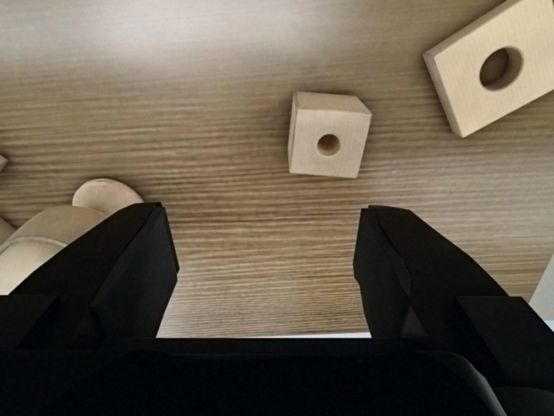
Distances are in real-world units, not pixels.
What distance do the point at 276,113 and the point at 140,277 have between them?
0.114m

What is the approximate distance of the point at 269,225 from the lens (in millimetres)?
191

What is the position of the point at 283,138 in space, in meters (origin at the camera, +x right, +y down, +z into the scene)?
(0.003, -0.035, 0.163)

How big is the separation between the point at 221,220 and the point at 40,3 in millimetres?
127

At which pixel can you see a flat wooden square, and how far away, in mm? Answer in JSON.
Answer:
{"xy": [526, 43], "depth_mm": 131}

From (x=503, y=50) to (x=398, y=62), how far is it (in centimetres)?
4.6

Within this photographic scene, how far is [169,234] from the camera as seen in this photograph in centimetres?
8.4

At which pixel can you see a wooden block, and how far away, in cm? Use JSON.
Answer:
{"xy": [328, 136], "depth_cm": 15.4}

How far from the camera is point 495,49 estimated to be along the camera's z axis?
0.132m

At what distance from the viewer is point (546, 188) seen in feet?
0.579

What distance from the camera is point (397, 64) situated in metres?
0.144

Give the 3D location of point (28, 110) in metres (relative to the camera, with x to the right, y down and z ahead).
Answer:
(-0.122, -0.048, 0.156)

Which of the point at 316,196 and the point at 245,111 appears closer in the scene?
the point at 245,111

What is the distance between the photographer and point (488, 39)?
0.130m

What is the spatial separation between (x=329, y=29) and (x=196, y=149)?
8.5cm

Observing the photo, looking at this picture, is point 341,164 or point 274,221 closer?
point 341,164

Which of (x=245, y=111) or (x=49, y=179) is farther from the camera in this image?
(x=49, y=179)

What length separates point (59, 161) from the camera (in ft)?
0.559

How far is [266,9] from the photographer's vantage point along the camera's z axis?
133 mm
